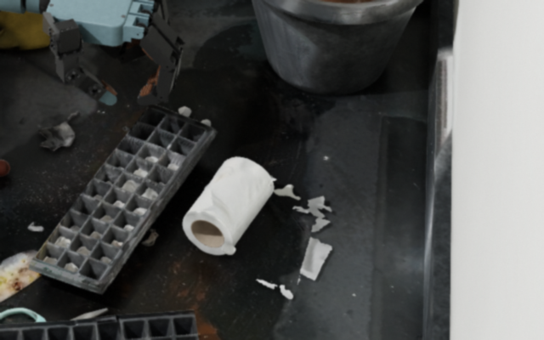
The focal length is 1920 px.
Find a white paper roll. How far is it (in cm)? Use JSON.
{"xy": [206, 219], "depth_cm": 214.1}
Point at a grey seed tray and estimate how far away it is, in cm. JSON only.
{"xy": [160, 132], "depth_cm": 225.7}
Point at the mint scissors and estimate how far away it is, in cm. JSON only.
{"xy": [16, 310], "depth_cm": 208.9}
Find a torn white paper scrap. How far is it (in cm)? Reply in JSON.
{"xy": [320, 250], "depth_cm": 218.5}
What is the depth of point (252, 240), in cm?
219.5
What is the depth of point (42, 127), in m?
2.302
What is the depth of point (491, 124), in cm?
180.3
